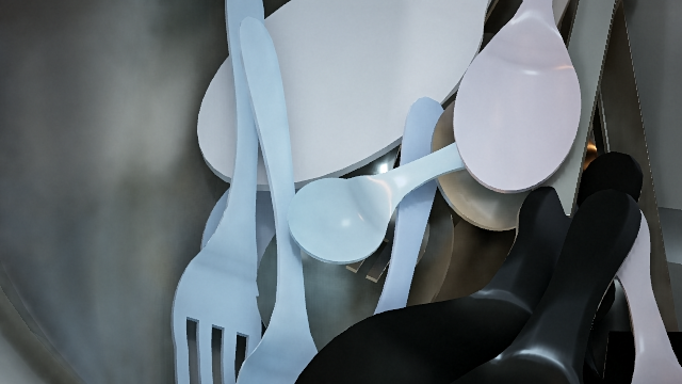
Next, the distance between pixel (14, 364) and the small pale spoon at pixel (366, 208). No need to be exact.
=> Around 19cm.
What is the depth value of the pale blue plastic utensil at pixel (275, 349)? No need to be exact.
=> Around 37cm.
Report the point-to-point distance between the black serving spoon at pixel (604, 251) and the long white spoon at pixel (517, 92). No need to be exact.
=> Around 7cm.
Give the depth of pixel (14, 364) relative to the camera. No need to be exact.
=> Around 21cm.
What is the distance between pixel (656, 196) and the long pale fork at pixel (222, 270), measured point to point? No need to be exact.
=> Around 14cm.
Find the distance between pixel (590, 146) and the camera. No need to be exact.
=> Around 42cm.
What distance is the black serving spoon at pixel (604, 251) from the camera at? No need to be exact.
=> Around 37cm.
